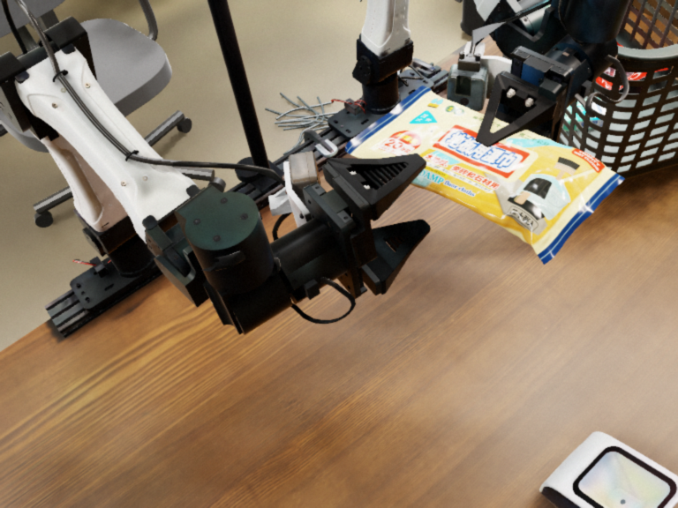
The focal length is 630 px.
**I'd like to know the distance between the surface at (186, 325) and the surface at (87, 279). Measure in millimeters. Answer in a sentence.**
The distance from the surface at (186, 325) to the surface at (87, 279) is 176 millimeters.

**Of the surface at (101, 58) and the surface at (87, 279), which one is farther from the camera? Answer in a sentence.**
Between the surface at (87, 279) and the surface at (101, 58), the object deeper in the scene is the surface at (101, 58).

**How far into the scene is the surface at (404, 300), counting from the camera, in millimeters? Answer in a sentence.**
The distance between the lens and the surface at (404, 300) is 901 millimeters.

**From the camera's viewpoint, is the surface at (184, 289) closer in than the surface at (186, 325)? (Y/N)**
Y.

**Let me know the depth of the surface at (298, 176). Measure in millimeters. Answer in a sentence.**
Seen from the camera, the surface at (298, 176) lies at a depth of 585 millimeters.

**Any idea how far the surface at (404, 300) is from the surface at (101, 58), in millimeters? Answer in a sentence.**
A string stretched from the surface at (404, 300) to the surface at (101, 58) would measure 1385 millimeters.

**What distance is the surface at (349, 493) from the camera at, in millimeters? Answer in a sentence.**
In this image, the depth of the surface at (349, 493) is roughly 746 millimeters.

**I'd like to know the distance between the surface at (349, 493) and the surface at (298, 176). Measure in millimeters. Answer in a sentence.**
The vector from the surface at (349, 493) to the surface at (298, 176) has a length of 391 millimeters.

